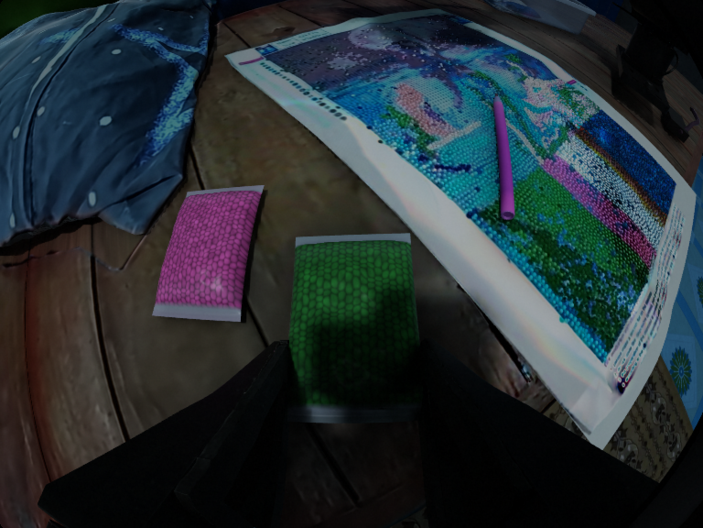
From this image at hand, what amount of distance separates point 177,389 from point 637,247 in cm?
25.0

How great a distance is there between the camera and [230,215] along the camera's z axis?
0.13m

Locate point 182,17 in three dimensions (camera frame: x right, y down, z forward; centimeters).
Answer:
(-17.7, -25.8, 20.5)

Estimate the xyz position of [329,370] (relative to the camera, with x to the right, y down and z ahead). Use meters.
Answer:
(-0.007, 0.031, 0.084)

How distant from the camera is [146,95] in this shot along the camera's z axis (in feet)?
0.51

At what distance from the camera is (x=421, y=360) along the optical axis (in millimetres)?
87

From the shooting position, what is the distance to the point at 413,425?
9.9cm

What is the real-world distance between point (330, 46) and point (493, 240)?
225mm

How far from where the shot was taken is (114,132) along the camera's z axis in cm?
13.3

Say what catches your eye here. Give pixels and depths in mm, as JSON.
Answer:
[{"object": "diamond painting canvas", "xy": [612, 219], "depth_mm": 134}, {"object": "purple pen", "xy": [506, 192], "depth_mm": 133}, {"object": "green bead packet", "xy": [340, 277], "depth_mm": 98}, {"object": "pink bead packet", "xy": [212, 260], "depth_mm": 116}]

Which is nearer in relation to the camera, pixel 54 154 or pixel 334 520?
pixel 334 520

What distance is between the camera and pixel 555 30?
0.31m

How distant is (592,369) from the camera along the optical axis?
99 millimetres

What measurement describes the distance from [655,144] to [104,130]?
0.48 m

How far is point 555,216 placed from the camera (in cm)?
13.6

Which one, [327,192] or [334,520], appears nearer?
[334,520]

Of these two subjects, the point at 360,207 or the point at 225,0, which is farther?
the point at 225,0

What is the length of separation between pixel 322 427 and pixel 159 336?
3.26 inches
